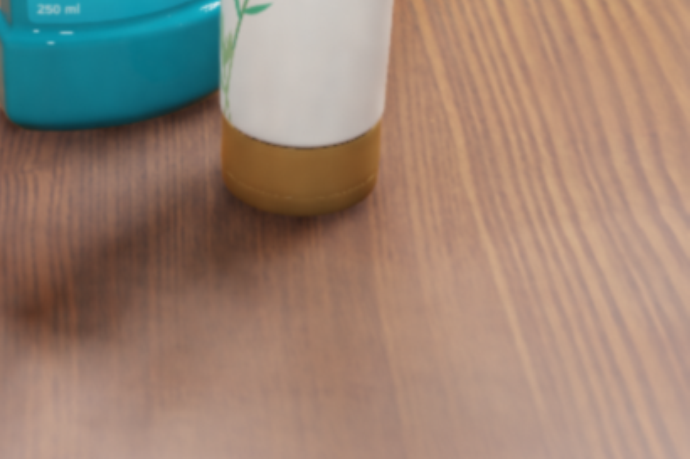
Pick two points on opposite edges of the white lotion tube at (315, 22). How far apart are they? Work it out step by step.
Actual size: about 4.9 cm
Edge pixels: (220, 22), (392, 22)
Size in pixels = 392 - 220 = 172 px
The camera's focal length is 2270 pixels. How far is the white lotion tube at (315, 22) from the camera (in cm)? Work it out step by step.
Depth = focal length * actual size / size in pixels = 2270 * 4.9 / 172 = 64.7 cm
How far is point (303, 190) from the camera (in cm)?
65.4
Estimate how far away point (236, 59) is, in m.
0.643
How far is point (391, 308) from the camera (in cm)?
62.3
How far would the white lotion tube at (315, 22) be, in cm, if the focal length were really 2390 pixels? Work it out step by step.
Depth = focal length * actual size / size in pixels = 2390 * 4.9 / 172 = 68.1 cm
